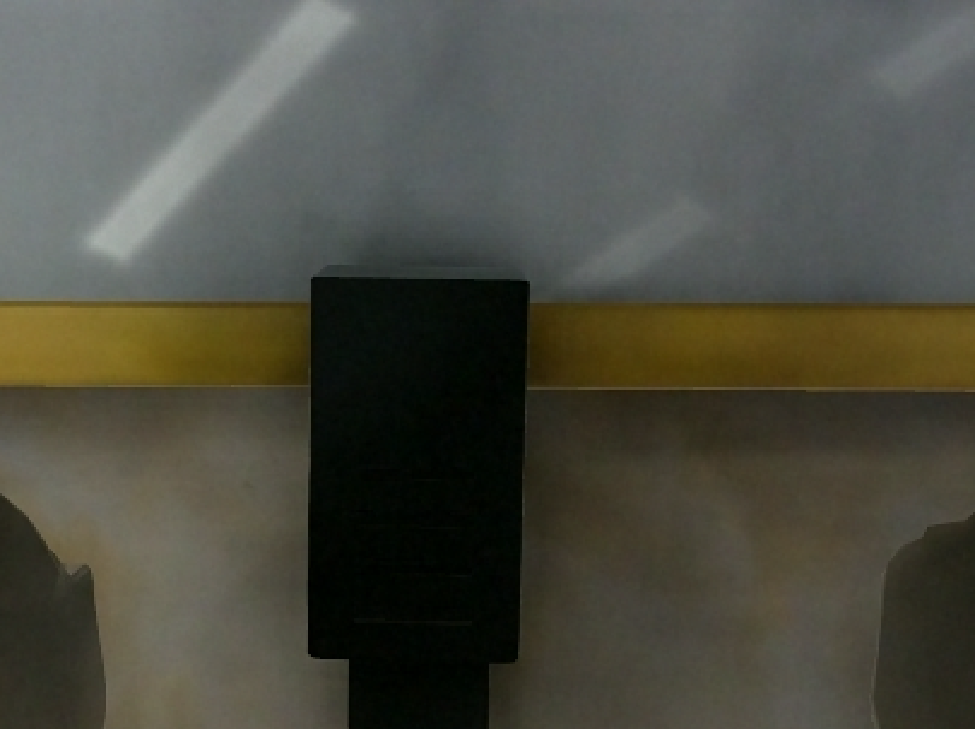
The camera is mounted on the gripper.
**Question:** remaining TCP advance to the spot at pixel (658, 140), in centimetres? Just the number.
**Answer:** 2.0

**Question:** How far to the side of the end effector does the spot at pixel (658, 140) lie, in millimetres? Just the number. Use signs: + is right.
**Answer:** 10

